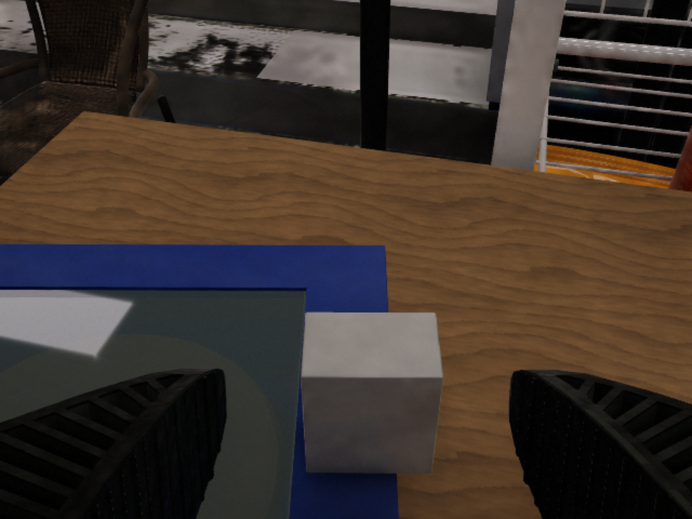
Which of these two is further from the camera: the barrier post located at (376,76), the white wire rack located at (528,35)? barrier post
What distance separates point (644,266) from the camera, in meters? 0.198
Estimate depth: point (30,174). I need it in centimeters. 23.4
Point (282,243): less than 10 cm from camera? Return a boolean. False
